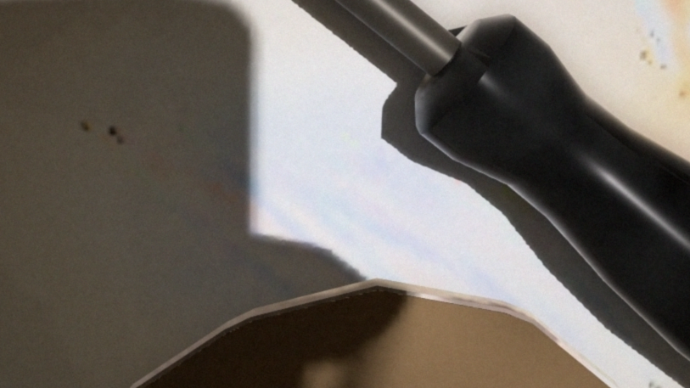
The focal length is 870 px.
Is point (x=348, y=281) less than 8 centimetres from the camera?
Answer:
Nope
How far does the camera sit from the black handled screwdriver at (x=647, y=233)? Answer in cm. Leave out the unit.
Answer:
11.8
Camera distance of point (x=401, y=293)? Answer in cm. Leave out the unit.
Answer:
7.5
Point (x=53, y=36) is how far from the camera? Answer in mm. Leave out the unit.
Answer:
131
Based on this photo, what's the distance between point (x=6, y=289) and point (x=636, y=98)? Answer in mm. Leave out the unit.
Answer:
105
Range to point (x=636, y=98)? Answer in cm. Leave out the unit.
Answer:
13.5
